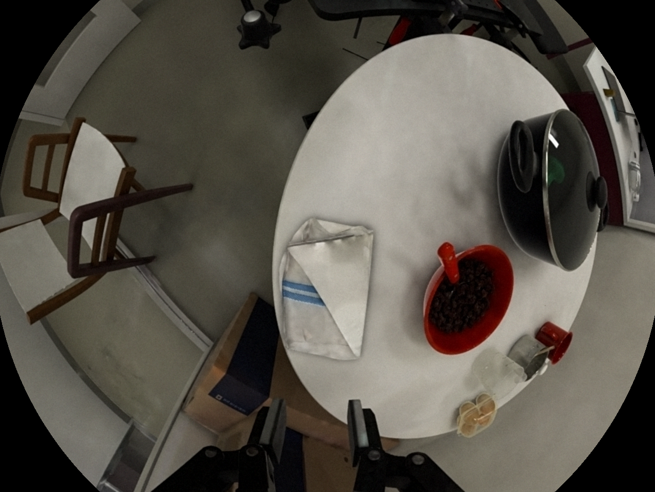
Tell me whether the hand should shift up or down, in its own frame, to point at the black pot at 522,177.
up
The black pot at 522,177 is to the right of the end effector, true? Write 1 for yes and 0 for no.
1
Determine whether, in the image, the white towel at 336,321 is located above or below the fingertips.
above
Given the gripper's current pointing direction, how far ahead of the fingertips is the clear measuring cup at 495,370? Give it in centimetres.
16.2 centimetres
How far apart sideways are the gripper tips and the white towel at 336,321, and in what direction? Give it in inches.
0.7 inches right
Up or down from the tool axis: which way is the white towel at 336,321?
down
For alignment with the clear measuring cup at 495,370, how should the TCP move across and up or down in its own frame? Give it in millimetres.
306 millimetres right, 147 millimetres down
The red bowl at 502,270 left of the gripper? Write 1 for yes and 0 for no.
0
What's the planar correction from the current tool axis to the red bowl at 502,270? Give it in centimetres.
26.1 centimetres right, 4.2 centimetres up
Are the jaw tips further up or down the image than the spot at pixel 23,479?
up
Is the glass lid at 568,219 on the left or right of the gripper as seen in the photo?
right
